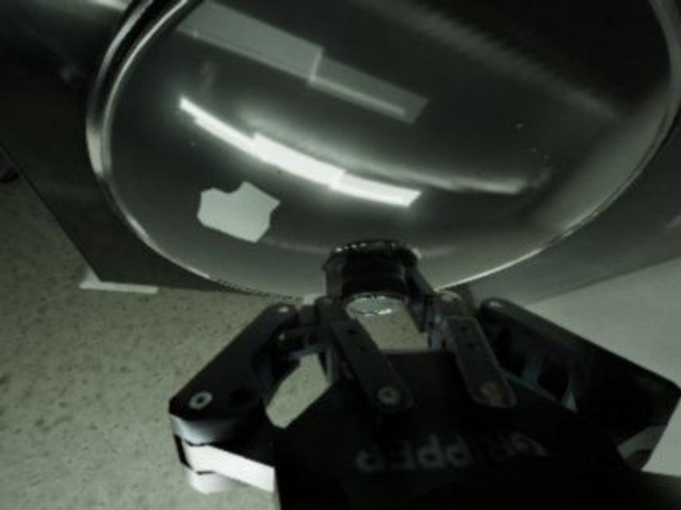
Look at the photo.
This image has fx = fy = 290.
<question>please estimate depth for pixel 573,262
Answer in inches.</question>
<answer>10.3 inches</answer>
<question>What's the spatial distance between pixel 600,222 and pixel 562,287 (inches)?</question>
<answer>6.0 inches</answer>
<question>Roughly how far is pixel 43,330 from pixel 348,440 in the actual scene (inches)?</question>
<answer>13.6 inches</answer>
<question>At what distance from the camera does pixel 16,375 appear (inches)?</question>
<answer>9.5 inches</answer>
